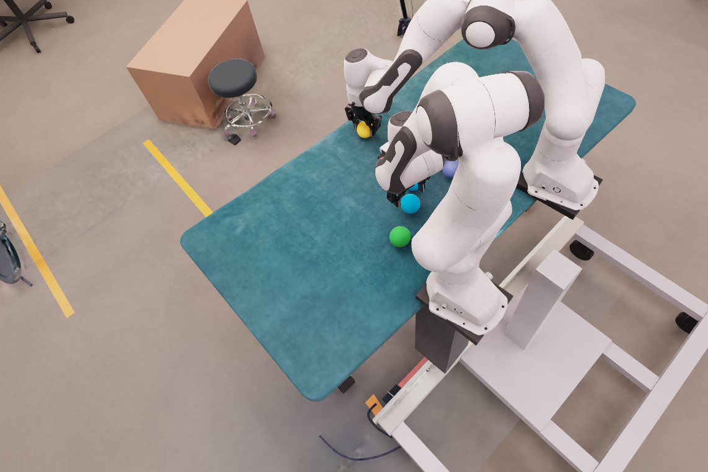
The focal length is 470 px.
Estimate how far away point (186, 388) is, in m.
1.970
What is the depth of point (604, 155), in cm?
240.2
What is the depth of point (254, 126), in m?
2.804
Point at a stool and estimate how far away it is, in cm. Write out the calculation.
Location: (235, 76)
Edges: (230, 59), (253, 136)
Span in the image = sqrt((253 - 230)^2 + (136 - 59)^2) = 80 px
Actual span: about 44.8 cm
Depth = focal length * actual span / span in the image = 470 * 44.8 / 80 = 263.2 cm
